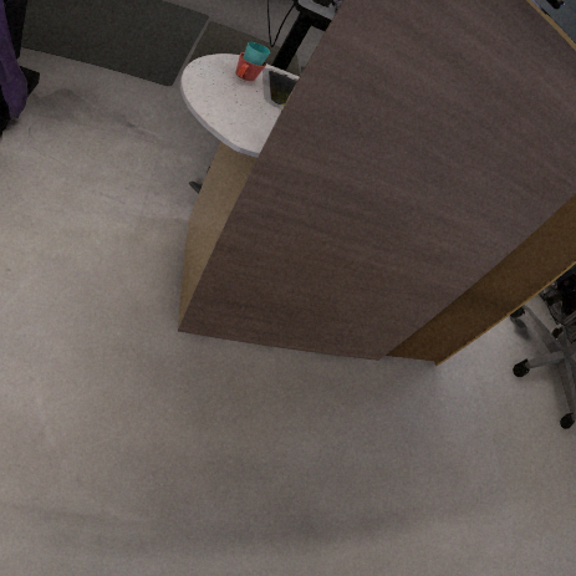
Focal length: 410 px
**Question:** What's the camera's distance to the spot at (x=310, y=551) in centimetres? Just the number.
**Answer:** 80.5

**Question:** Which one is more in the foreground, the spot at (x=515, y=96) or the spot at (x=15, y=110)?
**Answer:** spot at (x=515, y=96)

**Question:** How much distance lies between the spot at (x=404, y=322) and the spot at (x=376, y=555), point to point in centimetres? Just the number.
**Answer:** 62.5

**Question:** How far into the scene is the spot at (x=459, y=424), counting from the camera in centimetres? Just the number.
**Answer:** 123.3

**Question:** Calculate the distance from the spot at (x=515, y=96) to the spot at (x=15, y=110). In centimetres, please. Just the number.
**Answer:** 141.8

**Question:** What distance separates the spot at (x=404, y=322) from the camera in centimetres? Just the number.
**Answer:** 106.6

